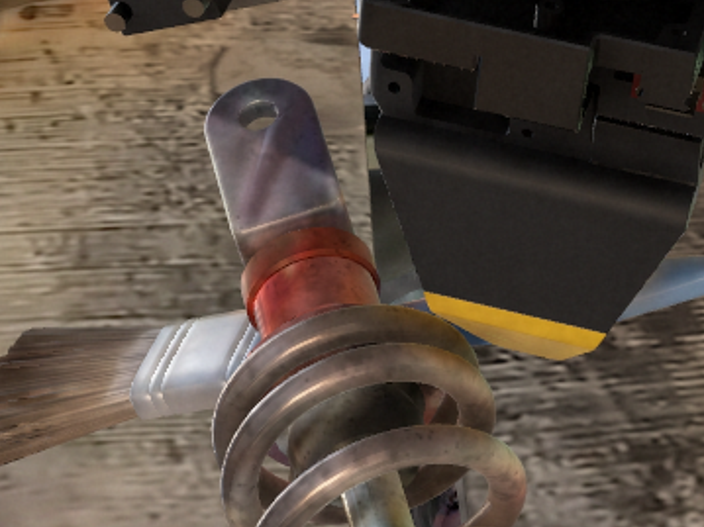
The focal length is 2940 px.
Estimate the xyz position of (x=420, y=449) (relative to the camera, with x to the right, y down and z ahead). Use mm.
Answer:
(13, 34, 543)

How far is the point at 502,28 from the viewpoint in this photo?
1.662ft

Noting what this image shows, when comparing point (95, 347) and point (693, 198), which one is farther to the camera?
point (95, 347)

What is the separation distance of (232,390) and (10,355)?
0.107 m

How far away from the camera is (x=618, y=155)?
0.538 m

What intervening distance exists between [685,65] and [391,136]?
64 mm

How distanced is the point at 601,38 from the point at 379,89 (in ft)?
0.172

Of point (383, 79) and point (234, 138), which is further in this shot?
point (234, 138)

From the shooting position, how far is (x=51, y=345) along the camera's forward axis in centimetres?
66.1

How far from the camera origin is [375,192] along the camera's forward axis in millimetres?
1760

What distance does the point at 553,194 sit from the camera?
54.0 centimetres

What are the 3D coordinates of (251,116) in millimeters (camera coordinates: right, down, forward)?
(-21, -32, 629)

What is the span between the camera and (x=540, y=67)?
50.8cm

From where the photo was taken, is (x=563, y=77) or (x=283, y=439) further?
(x=283, y=439)

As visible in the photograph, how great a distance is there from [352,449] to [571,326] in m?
0.050

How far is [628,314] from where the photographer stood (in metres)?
0.588

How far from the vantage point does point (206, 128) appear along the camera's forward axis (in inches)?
24.61
